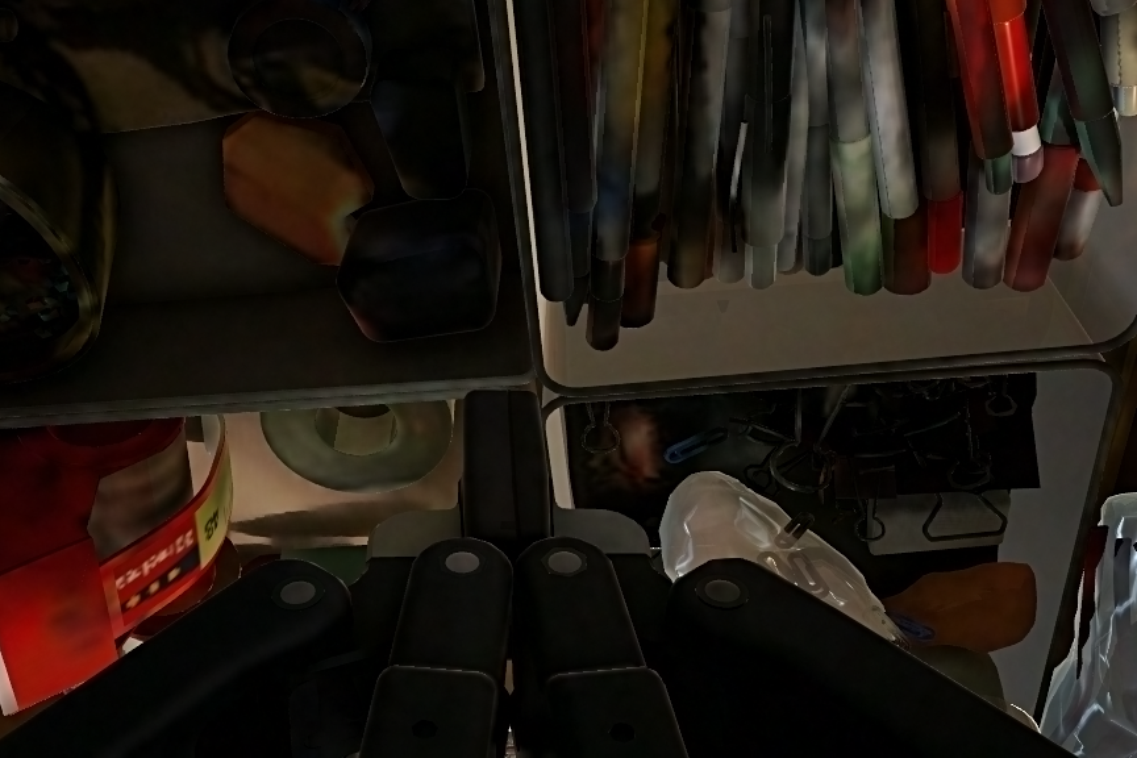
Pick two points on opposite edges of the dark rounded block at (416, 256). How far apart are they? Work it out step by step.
Real size ≈ 3.9 cm
Endpoints: (409, 201), (428, 336)
Size in pixels = √((428 - 409)² + (336 - 201)²) = 136 px
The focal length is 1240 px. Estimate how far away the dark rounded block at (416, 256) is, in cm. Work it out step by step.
Depth = focal length · real size / size in pixels = 1240 · 3.9 / 136 = 35.6 cm
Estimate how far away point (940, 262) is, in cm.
30.8
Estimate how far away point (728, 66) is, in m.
0.290
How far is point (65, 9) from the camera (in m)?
0.311
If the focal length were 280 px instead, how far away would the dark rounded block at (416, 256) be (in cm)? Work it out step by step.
Depth = focal length · real size / size in pixels = 280 · 3.9 / 136 = 8.0 cm
